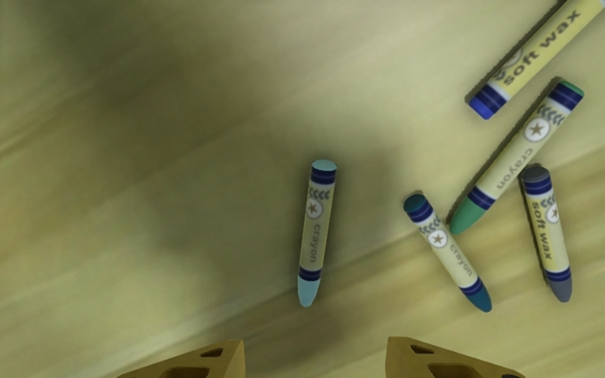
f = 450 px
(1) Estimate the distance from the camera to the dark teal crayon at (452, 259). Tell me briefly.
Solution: Close to 19.6 cm.
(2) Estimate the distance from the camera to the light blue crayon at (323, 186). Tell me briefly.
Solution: Close to 17.9 cm.
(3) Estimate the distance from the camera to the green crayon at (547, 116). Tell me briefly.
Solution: Close to 16.8 cm.
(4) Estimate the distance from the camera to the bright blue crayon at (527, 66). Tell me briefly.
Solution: Close to 15.9 cm.
